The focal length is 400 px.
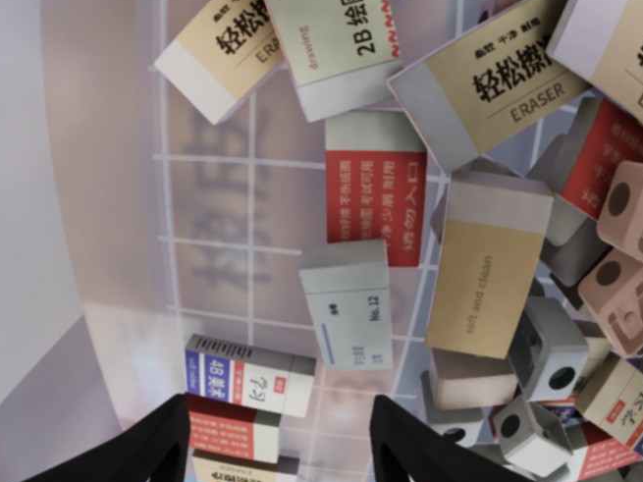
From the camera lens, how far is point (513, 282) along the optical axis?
0.095 m

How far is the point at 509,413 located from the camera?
116 mm

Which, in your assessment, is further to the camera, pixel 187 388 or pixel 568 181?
pixel 187 388

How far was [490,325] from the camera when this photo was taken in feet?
0.338

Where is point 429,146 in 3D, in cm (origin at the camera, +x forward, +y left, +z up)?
(8.9, -2.5, 2.2)

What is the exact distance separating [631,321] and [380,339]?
0.257 feet

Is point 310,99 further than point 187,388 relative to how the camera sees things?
No

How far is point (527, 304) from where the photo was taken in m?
0.106

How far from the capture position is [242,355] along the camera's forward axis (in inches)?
5.41

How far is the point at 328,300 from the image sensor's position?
11.0cm

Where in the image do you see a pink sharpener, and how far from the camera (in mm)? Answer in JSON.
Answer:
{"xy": [642, 207], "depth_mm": 66}

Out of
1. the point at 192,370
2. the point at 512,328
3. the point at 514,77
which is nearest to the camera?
the point at 514,77

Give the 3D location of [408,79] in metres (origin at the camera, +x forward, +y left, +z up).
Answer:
(0.083, -0.020, 0.036)

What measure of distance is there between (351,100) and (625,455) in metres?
0.169

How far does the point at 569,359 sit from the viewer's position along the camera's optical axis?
8.8 cm

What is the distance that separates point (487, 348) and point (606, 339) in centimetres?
4.7

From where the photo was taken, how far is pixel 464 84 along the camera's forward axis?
8.2 cm

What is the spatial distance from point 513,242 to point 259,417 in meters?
0.117
